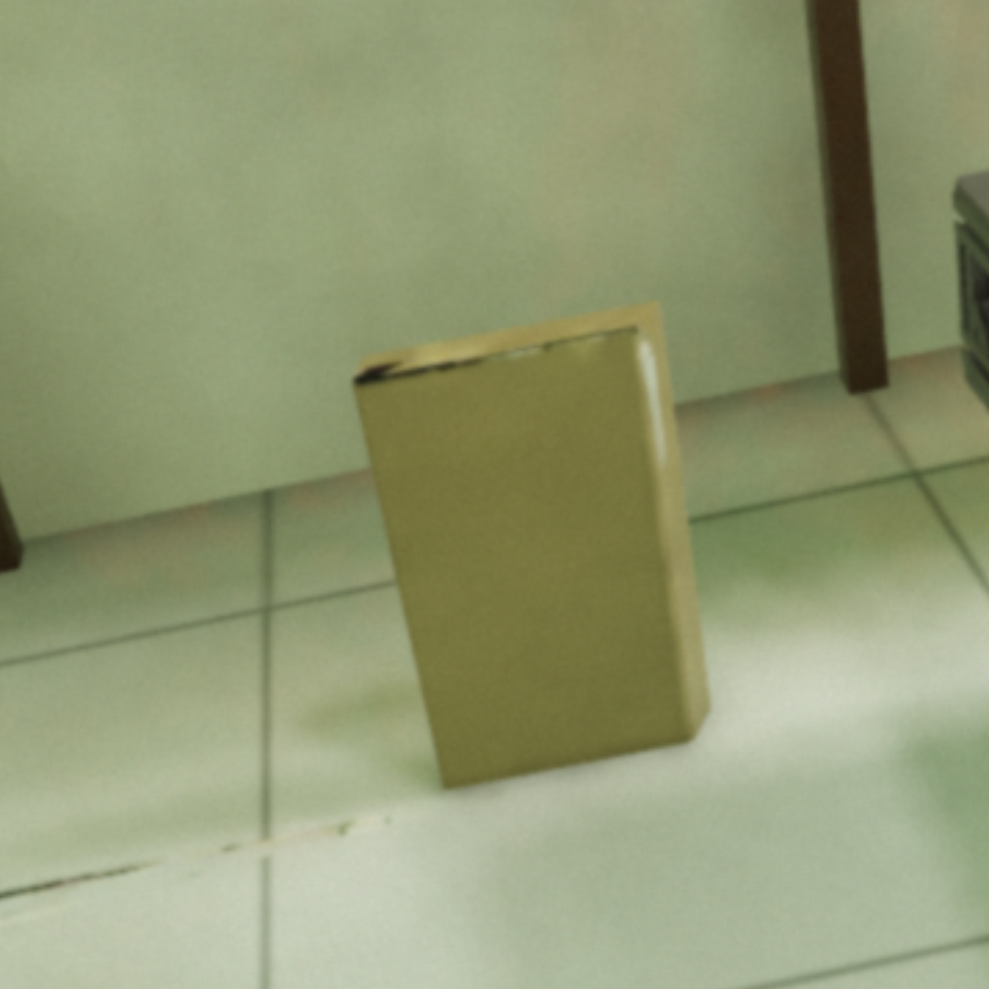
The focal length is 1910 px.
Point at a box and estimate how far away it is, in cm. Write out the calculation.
Location: (506, 603)
Opposite edges: (395, 575), (687, 517)
Size in pixels = √((687 − 395)² + (575 − 517)²) = 298 px
Actual size ≈ 21.4 cm
Depth = focal length × actual size ÷ size in pixels = 1910 × 21.4 ÷ 298 = 137.2 cm
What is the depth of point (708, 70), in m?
1.760
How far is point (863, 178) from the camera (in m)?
1.771
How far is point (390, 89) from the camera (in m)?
1.727
